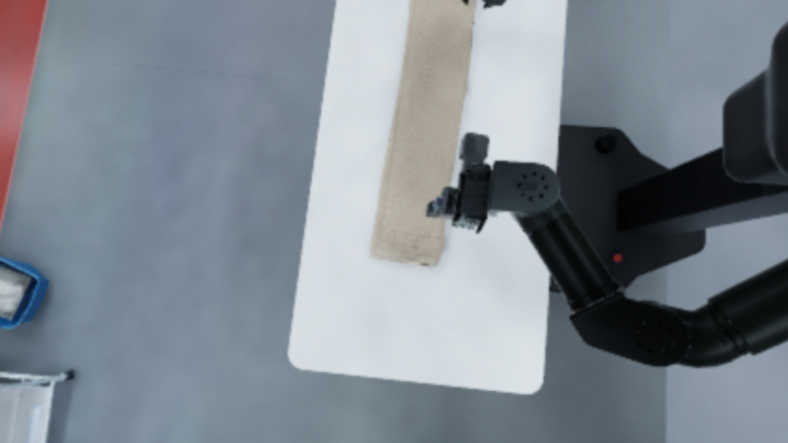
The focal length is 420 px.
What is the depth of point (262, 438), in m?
1.721
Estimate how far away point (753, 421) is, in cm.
167.9
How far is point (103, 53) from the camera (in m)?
1.957
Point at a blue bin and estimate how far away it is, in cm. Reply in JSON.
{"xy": [40, 296], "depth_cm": 178.5}
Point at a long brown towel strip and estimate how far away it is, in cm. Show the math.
Pixel: (413, 232)
Endpoints: (396, 103), (460, 113)
Span in pixels = sqrt((460 - 396)^2 + (113 - 103)^2) = 65 px
Physical span ≈ 16.0 cm
Distance = focal length * physical span / span in pixels = 420 * 16.0 / 65 = 103.4 cm
